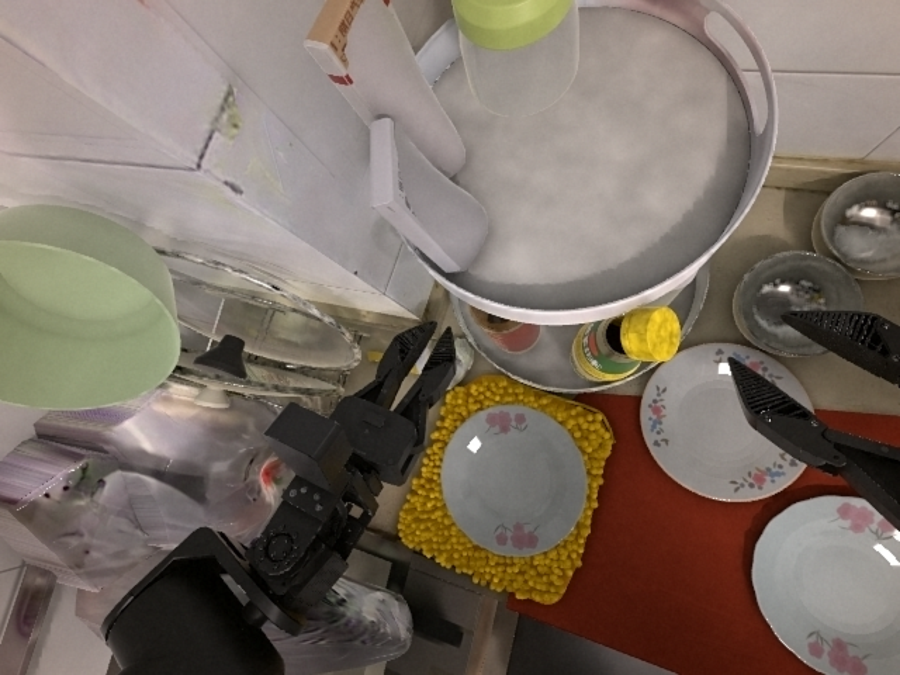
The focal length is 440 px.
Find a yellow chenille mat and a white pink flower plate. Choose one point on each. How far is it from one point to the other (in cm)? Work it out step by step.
Yellow chenille mat: pixel (425, 515), depth ≈ 54.2 cm
White pink flower plate: pixel (508, 471), depth ≈ 53.6 cm
Offset across the image ≈ 11.5 cm
Depth offset = 54.2 − 53.6 = 0.6 cm
Total distance = √(offset across the image² + depth offset²) = √(11.5² + 0.6²) = 11.5 cm
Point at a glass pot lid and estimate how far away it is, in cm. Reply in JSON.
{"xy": [305, 378], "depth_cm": 60.6}
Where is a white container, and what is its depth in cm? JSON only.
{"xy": [459, 220], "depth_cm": 26.8}
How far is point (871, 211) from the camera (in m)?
0.488
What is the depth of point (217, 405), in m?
0.492
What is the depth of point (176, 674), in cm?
28.5
